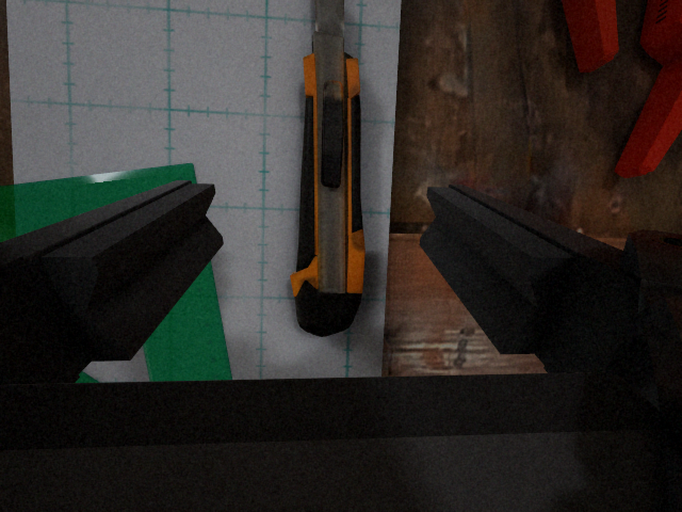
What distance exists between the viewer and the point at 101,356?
0.054 meters

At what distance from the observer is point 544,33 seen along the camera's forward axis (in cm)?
17.8

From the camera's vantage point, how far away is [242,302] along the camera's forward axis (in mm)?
165

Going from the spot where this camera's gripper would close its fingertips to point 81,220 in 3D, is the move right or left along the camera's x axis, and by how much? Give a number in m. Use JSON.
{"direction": "left", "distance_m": 0.044}

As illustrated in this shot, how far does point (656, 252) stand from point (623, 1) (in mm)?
247

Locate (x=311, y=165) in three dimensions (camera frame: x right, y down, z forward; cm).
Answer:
(-1.4, -4.4, 14.6)

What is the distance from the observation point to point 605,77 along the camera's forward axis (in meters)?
0.182

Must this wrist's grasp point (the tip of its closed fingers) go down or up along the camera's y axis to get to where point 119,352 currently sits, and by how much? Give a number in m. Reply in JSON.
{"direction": "down", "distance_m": 0.035}

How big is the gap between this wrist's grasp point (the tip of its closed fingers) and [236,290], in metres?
0.084

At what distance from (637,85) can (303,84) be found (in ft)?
0.680

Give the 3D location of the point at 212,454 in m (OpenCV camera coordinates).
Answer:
(-0.008, 0.012, 0.018)

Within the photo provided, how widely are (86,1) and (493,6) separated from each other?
22.1 centimetres

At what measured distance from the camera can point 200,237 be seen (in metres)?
0.091

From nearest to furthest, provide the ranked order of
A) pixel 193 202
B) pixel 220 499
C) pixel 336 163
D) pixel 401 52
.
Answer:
1. pixel 220 499
2. pixel 193 202
3. pixel 336 163
4. pixel 401 52

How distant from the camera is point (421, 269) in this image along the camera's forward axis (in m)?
0.175

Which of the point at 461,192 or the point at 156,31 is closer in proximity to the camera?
the point at 461,192

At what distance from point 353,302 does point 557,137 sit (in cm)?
16.5

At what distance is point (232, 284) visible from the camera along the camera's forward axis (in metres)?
0.164

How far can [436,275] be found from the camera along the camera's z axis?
0.578 ft

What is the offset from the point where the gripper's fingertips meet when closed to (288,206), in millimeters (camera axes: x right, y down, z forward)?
(-23, -10, 53)

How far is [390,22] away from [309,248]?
0.129 m

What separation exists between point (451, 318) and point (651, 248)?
0.148 metres

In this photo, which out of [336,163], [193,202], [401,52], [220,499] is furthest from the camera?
[401,52]

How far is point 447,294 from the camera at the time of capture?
0.583ft

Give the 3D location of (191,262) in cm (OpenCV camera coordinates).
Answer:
(-4.1, 0.2, 8.1)

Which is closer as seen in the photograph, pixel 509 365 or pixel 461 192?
pixel 461 192

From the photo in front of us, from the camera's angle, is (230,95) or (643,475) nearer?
(643,475)
